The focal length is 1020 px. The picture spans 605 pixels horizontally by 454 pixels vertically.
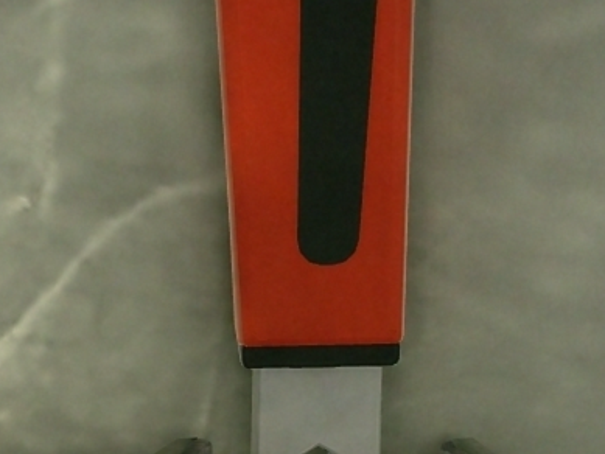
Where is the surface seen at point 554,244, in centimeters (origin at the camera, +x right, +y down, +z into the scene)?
(4.7, 0.3, 18.7)

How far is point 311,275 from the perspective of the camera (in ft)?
0.570

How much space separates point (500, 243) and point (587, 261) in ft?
0.054

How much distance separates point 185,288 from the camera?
0.192 metres

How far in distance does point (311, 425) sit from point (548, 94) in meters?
0.073

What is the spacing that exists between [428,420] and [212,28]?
0.083 metres

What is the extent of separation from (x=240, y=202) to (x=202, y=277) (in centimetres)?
2.4

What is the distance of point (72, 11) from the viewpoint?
18.5 centimetres

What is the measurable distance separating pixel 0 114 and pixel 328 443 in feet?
0.277

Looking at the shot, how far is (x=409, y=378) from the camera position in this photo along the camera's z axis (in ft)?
0.631

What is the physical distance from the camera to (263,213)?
0.172m

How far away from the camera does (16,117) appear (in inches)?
7.42

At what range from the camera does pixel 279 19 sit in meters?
0.167

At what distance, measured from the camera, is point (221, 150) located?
0.615 feet

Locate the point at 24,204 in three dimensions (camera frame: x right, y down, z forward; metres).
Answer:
(-0.052, -0.004, 0.191)

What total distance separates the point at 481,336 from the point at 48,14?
9.8 centimetres

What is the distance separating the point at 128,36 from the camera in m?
0.185

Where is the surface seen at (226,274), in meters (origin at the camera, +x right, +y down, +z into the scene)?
(-0.014, 0.009, 0.191)
